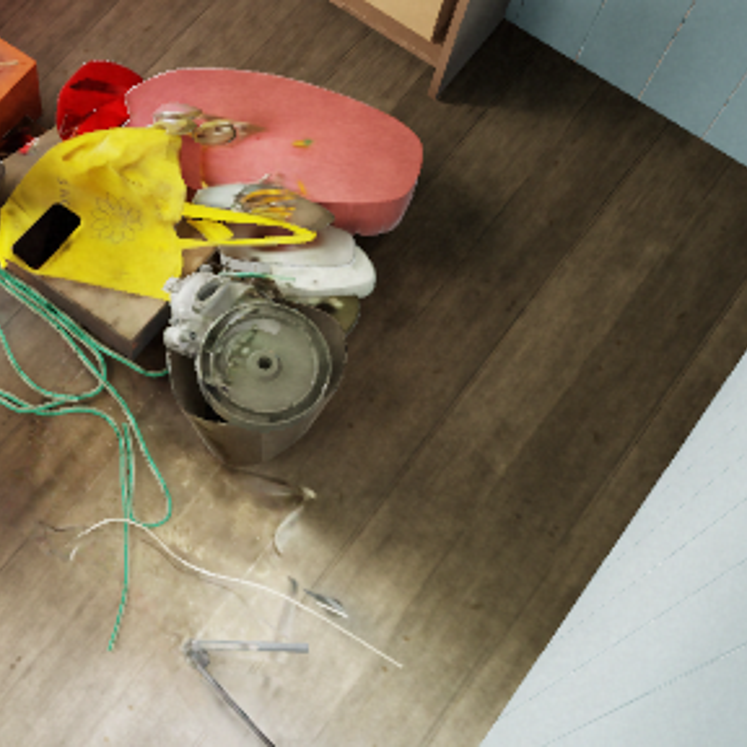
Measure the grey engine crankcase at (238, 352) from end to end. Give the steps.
Actual size ~ 38.7 cm
Edges: (171, 314), (321, 399)
Size in the image = sqrt((321 - 171)**2 + (399 - 314)**2) = 172 px
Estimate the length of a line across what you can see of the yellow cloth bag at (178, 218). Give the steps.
Actual size ~ 65.9 cm
Edges: (18, 185), (295, 242)
Size in the image = sqrt((295 - 18)**2 + (242 - 185)**2) = 283 px
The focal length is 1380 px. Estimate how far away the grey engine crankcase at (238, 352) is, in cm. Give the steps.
Depth = focal length * actual size / size in the image = 1380 * 38.7 / 172 = 310.5 cm
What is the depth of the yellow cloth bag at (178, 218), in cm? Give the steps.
Depth = focal length * actual size / size in the image = 1380 * 65.9 / 283 = 321.3 cm
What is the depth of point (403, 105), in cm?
354.7
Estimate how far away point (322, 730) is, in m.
2.94
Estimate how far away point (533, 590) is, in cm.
306.6
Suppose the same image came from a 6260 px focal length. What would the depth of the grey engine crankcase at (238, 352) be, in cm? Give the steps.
Depth = focal length * actual size / size in the image = 6260 * 38.7 / 172 = 1408.5 cm
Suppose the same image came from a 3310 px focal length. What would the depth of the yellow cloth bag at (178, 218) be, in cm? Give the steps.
Depth = focal length * actual size / size in the image = 3310 * 65.9 / 283 = 770.8 cm
